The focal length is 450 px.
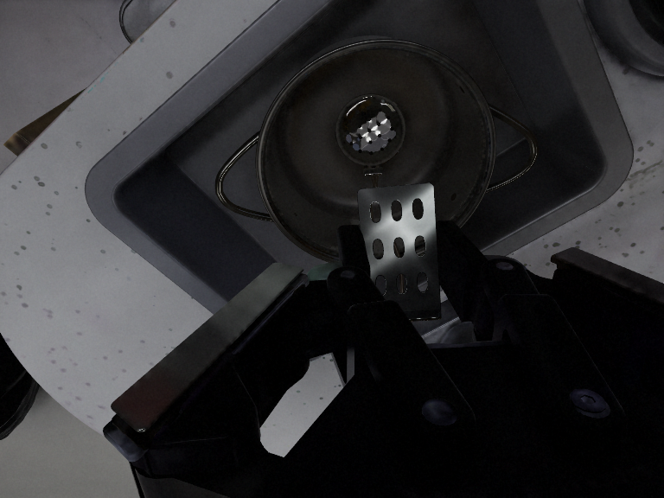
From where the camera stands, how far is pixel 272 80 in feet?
0.905

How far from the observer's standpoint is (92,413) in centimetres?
34.8

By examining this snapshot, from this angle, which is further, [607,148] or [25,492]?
[25,492]

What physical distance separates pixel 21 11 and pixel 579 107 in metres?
0.814

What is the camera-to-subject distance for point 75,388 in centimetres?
33.1

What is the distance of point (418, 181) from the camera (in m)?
0.313

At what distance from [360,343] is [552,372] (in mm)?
37

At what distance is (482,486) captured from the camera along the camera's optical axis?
0.068 m

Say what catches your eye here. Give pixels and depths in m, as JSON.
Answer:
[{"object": "slotted ladle", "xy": [379, 156], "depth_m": 0.288}, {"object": "spatula", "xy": [385, 196], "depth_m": 0.162}]

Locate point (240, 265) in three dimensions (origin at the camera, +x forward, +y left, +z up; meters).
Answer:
(0.313, 0.064, -0.012)

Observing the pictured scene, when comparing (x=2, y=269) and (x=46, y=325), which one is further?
(x=46, y=325)

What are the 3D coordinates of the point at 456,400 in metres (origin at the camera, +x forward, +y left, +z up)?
(0.075, -0.021, -0.025)

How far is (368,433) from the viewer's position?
77mm

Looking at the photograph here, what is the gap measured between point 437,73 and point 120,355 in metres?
0.281

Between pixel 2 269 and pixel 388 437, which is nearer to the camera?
pixel 388 437

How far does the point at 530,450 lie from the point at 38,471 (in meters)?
1.753

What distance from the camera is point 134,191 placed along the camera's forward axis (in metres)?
0.261

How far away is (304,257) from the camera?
35.2cm
